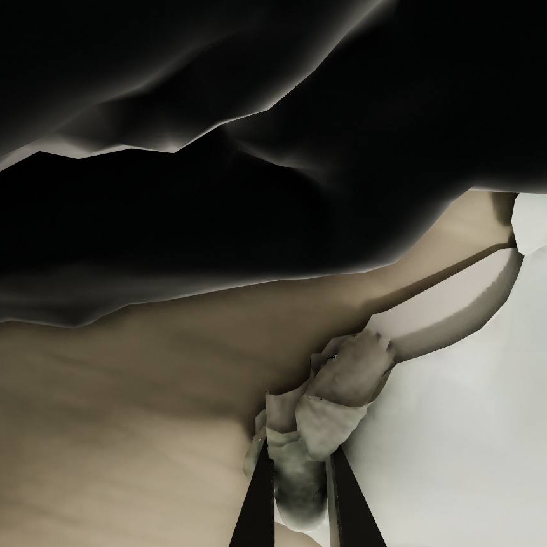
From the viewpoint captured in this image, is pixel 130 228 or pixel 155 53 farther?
pixel 130 228

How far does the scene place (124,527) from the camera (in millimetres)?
142

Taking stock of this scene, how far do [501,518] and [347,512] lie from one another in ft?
0.140

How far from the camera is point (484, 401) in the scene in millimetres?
130

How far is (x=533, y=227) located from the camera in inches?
4.84

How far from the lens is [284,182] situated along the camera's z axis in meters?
0.101

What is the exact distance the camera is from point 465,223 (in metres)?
0.130

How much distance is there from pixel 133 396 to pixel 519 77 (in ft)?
0.297

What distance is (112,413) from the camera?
137mm

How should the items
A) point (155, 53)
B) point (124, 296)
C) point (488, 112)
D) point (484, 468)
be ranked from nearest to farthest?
point (155, 53)
point (488, 112)
point (124, 296)
point (484, 468)

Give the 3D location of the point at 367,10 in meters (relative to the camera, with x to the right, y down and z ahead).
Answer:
(0.009, -0.025, 0.066)

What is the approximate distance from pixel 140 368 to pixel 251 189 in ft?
0.172

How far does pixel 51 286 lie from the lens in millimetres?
98

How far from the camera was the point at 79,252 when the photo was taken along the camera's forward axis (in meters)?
0.088

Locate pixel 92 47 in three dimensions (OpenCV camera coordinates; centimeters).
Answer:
(-1.1, -1.4, 4.5)

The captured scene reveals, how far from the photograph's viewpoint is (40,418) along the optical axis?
0.137 m

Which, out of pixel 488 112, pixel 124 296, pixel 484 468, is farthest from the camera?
pixel 484 468

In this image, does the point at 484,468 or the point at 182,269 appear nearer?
the point at 182,269

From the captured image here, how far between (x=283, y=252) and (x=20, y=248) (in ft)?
0.117

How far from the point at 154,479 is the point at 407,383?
53mm

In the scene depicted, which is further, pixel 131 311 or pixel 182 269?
pixel 131 311

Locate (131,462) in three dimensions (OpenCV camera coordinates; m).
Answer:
(-0.028, 0.037, 0.139)
